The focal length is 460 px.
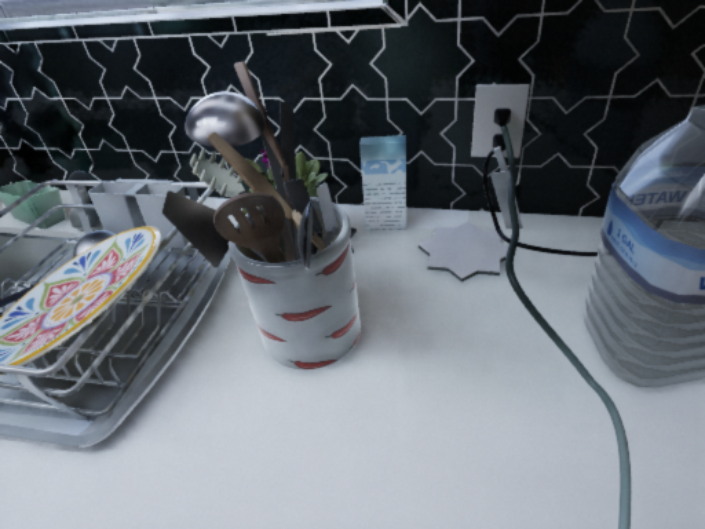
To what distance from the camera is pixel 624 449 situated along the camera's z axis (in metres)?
0.450

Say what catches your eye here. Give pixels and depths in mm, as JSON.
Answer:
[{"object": "slim carton", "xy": [387, 196], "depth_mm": 753}, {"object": "star tile", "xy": [485, 247], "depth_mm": 720}, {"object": "slotted spoon", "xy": [265, 227], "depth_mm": 443}, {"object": "cooking utensil", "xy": [197, 230], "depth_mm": 499}, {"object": "metal dish drying rack", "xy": [29, 386], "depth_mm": 467}, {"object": "floral plate", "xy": [120, 258], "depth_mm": 634}]

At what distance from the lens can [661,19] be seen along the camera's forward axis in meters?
0.580

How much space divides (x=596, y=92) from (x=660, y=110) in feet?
0.298

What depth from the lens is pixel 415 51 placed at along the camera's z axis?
676mm

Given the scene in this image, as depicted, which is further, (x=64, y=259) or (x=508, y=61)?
(x=64, y=259)

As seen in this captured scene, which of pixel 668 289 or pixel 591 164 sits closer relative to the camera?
pixel 668 289

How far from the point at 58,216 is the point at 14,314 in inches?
14.71

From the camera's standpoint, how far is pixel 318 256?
471mm

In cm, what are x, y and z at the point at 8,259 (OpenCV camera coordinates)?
(-74.2, -1.0, 98.8)

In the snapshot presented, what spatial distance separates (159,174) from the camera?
0.948 m

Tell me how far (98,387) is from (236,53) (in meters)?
0.543

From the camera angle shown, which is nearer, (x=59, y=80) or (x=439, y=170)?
(x=439, y=170)

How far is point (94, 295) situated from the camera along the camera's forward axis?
570 millimetres

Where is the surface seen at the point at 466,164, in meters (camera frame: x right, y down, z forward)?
(0.191, -0.168, 0.767)

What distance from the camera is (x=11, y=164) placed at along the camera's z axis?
103.8cm

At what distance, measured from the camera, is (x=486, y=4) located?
0.617m

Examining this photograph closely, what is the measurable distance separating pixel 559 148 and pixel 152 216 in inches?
25.52
